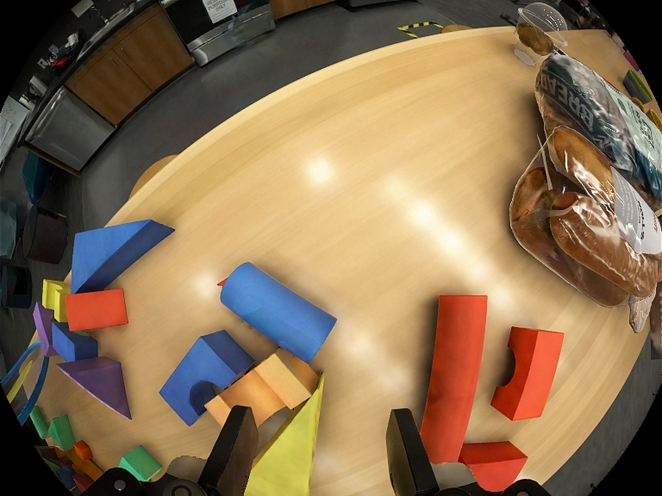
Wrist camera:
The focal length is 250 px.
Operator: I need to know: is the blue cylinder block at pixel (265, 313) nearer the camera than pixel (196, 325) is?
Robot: Yes.
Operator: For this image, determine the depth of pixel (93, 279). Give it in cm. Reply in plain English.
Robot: The depth of pixel (93, 279) is 17.0 cm.
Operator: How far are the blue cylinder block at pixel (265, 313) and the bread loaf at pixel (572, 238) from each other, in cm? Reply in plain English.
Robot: Between the blue cylinder block at pixel (265, 313) and the bread loaf at pixel (572, 238), the distance is 21.9 cm.
